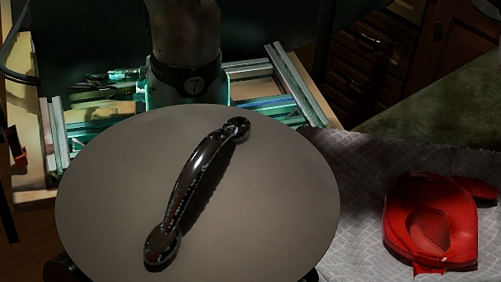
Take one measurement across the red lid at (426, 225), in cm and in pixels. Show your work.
Actual size ≈ 12.5 cm
Endpoints: (382, 219), (477, 233)
Size in pixels = √((477 − 382)² + (233 − 219)²) = 96 px
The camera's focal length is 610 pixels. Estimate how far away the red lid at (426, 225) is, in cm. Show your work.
Depth = focal length × actual size / size in pixels = 610 × 12.5 / 96 = 79.4 cm
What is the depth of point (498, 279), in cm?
74.4
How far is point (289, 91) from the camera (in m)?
1.210
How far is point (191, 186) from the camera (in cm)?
35.6
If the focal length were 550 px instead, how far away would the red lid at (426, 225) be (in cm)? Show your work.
Depth = focal length × actual size / size in pixels = 550 × 12.5 / 96 = 71.6 cm
